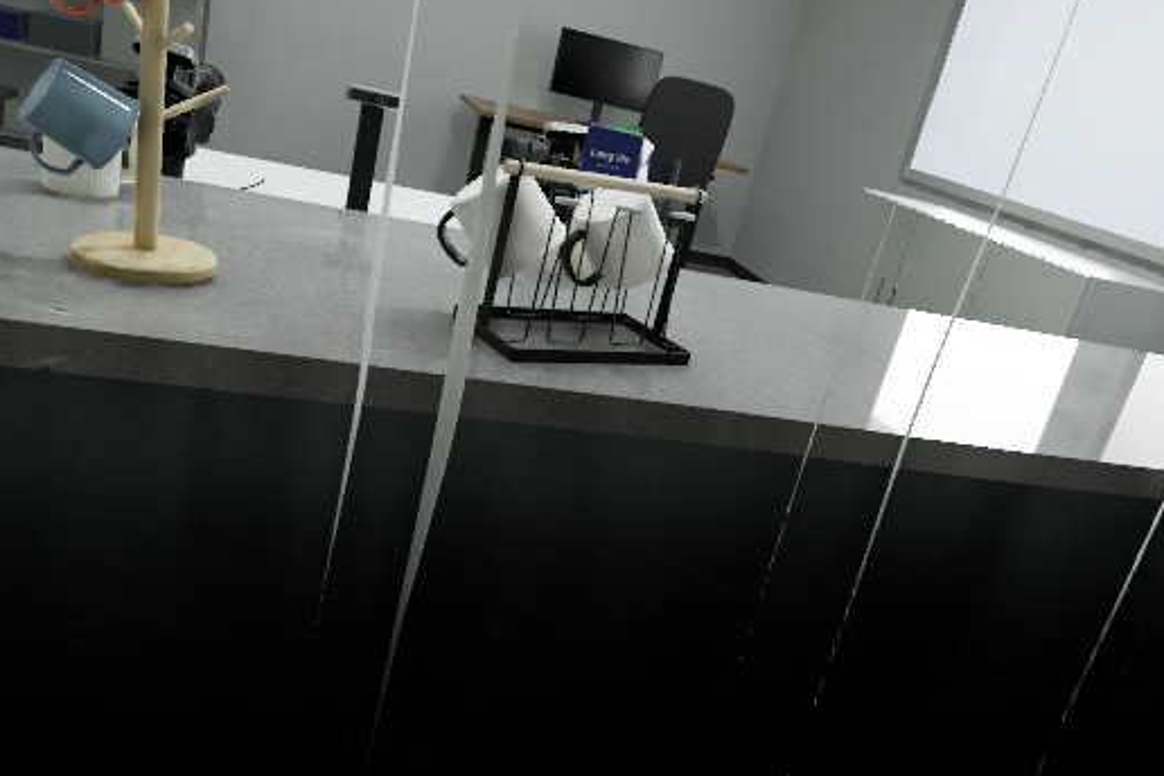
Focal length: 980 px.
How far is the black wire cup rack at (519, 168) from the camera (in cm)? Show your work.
Actual size ~ 18.9 cm
Edges: (578, 362), (610, 176)
Size in pixels = sqrt((610 - 578)**2 + (362 - 176)**2) = 189 px
Depth = focal length * actual size / size in pixels = 980 * 18.9 / 189 = 98.0 cm
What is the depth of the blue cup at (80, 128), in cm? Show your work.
Actual size ~ 8.9 cm
Edges: (24, 97), (119, 150)
Size in pixels = sqrt((119 - 24)**2 + (150 - 97)**2) = 109 px
Depth = focal length * actual size / size in pixels = 980 * 8.9 / 109 = 80.0 cm
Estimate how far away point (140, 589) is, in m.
0.86
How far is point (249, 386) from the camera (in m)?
0.81
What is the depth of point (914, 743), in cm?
120.4
